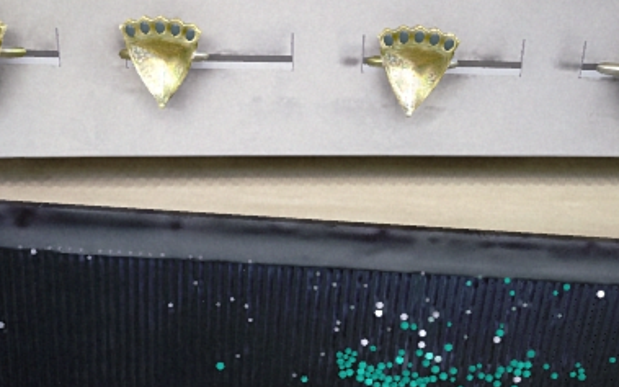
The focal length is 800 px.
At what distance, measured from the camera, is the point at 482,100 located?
0.10 meters

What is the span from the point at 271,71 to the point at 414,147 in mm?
21

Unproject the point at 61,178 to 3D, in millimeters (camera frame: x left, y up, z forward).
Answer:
(37, 2, 119)

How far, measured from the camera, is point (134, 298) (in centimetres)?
12.3

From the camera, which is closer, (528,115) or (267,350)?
(528,115)

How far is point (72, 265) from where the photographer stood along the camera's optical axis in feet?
0.40

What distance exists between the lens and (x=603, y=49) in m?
0.10

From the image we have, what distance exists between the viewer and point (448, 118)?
0.11m

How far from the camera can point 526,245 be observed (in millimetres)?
122

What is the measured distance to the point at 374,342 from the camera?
0.416 ft

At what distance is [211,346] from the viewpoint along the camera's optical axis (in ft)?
0.41

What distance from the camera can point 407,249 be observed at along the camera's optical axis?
0.12 m

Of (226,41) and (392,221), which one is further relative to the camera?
(392,221)

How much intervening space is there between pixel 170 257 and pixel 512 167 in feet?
0.17

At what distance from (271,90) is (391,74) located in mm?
15

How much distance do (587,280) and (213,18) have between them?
69mm

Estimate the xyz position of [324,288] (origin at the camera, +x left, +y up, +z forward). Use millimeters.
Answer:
(-2, -15, 123)

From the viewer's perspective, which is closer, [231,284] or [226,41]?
[226,41]

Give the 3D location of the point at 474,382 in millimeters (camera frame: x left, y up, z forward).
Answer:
(-27, -31, 130)
